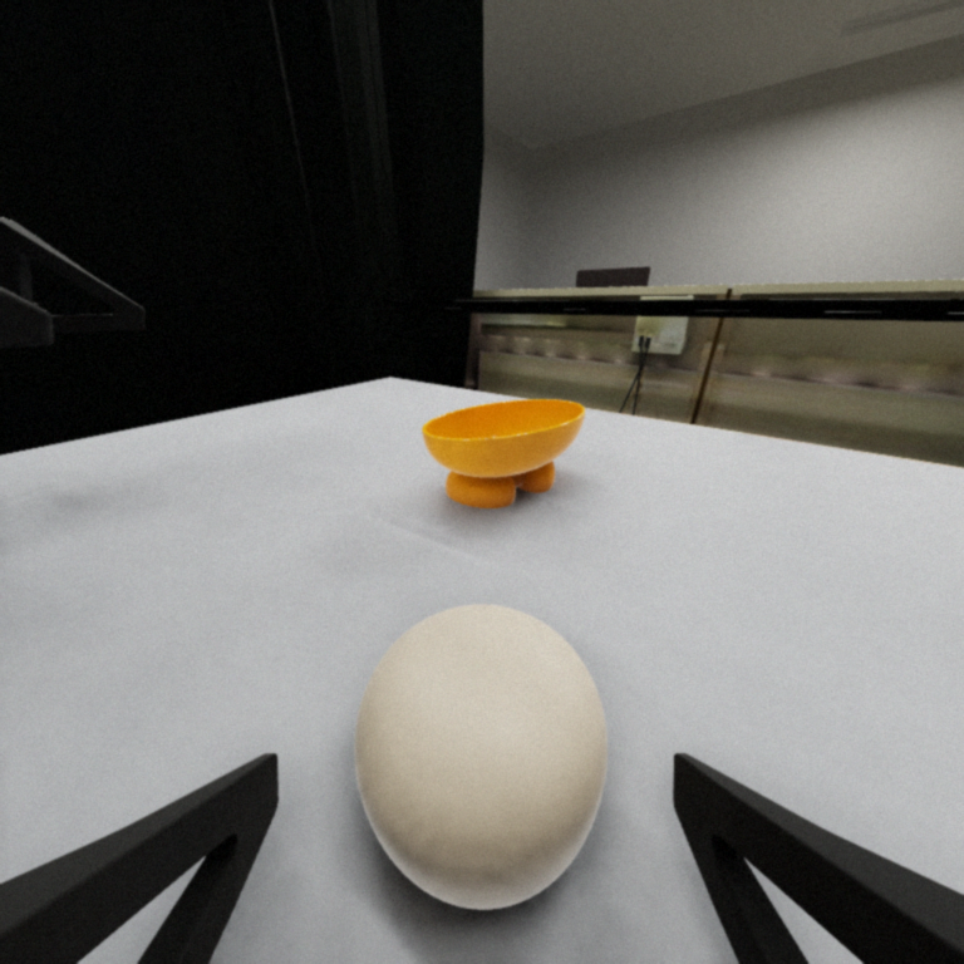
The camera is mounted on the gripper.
- distance left right from fingers to the point at x=850, y=527?
(A) left 0.232 m
(B) right 0.232 m
- B
- Which is closest to the pincers, the point at x=163, y=583 or the orange bowl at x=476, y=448?
(A) the orange bowl
(B) the point at x=163, y=583
- A
- If I'm looking through this camera, how far away is the point at x=850, y=527?
(A) 0.220 m
(B) 0.381 m
- A
